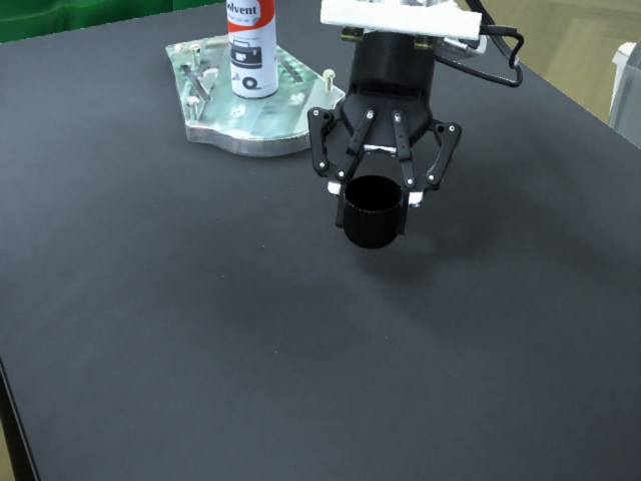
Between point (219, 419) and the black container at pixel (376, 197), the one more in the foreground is point (219, 419).
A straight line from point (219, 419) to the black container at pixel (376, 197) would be 26.4 centimetres long.
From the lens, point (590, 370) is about 93.5 centimetres away.
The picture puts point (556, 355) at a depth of 95.1 centimetres.
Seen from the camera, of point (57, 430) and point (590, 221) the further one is point (590, 221).
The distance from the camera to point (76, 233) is 111.4 centimetres.
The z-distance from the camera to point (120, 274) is 105.8 centimetres.
